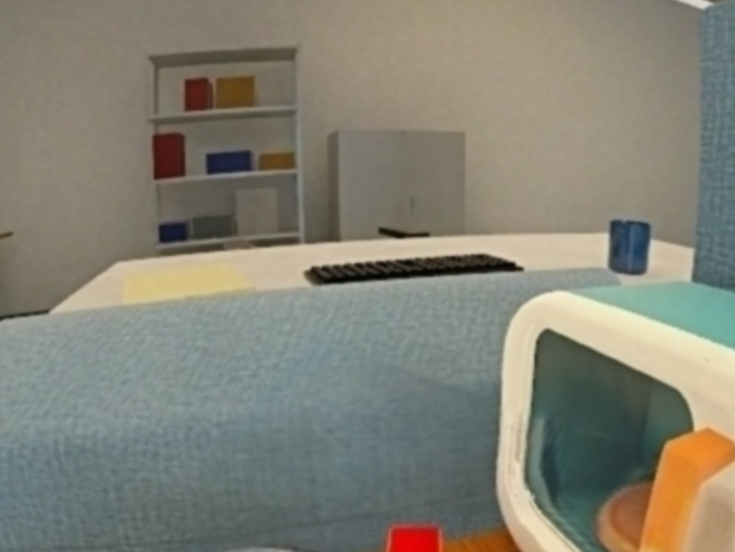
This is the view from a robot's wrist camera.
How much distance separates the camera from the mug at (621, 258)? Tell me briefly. Relative to the camera, the mug at (621, 258) sits at a depth of 34 in.
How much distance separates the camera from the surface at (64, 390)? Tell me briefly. Relative to the camera, the surface at (64, 390) sits at a depth of 12 in.
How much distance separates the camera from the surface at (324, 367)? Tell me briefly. Relative to the camera, the surface at (324, 367) sits at a depth of 14 in.
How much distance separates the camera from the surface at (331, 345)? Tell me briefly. Relative to the camera, the surface at (331, 345) sits at a depth of 14 in.
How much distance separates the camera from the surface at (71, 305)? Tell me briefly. Relative to the camera, the surface at (71, 305) sits at a depth of 30 in.
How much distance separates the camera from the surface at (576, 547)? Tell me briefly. Relative to the camera, the surface at (576, 547) sits at a depth of 8 in.
